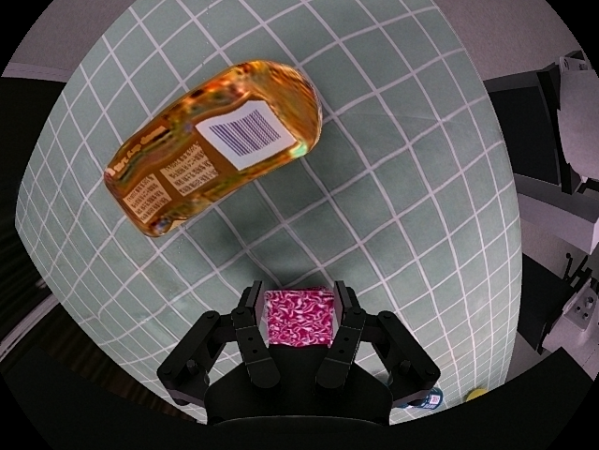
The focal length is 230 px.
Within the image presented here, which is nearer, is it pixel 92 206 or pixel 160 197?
pixel 160 197

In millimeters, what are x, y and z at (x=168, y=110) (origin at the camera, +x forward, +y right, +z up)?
(104, -74, 65)

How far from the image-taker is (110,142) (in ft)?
0.49

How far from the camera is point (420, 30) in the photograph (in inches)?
4.83

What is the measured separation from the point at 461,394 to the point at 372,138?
546mm

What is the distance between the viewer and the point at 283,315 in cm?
18.1

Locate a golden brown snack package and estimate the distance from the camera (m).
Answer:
[190, 151], 0.116 m

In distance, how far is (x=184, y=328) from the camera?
215 mm

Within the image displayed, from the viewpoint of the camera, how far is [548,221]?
0.29 m

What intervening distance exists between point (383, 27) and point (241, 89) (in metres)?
0.13

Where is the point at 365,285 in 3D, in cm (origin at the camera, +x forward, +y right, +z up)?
(19.7, 6.0, -5.5)

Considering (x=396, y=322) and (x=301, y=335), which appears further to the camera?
(x=301, y=335)

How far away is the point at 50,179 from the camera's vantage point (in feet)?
0.50

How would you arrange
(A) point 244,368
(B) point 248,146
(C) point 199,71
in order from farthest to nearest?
1. (C) point 199,71
2. (B) point 248,146
3. (A) point 244,368

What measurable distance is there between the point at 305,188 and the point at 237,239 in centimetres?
6.8

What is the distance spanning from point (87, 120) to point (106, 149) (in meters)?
0.04

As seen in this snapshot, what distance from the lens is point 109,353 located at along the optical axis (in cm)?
24.6

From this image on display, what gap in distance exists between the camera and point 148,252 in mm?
183
